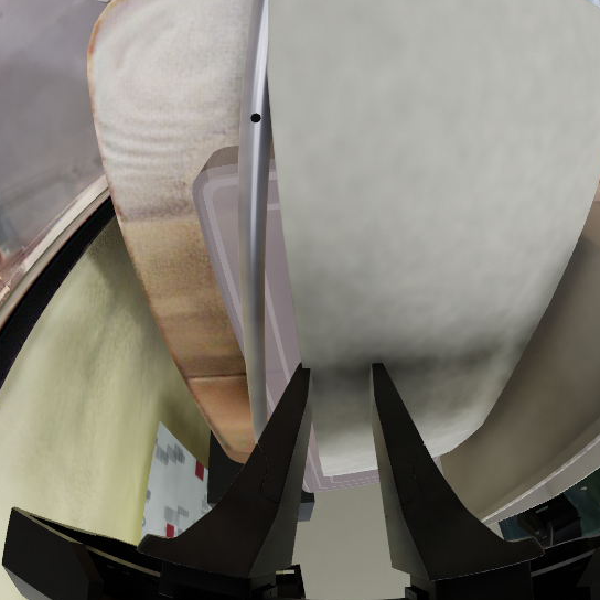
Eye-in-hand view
In three-dimensional space, how far apart are pixel (351, 310) and the beige rectangular slab at pixel (400, 98), in mm?
roughly 57 millimetres
What distance separates pixel (109, 163) from pixel (250, 439), in mm?
roughly 201 millimetres
distance from pixel (373, 173) to pixel (451, 214), in mm?
roughly 24 millimetres
I'm trying to figure out if pixel (250, 439) or the beige rectangular slab at pixel (400, 98) is closer to the camera. Which?
the beige rectangular slab at pixel (400, 98)
How far is pixel (563, 392) from me, looking through this camera, in mm?
roughly 97 millimetres
Compute the norm of the vector from pixel (174, 304) to pixel (563, 392). Give it in mm.
roughly 166 millimetres
depth from camera for pixel (373, 173)
Give it in mm.
roughly 65 millimetres
What's the distance to pixel (174, 304) from the camera position, in mm?
roughly 140 millimetres
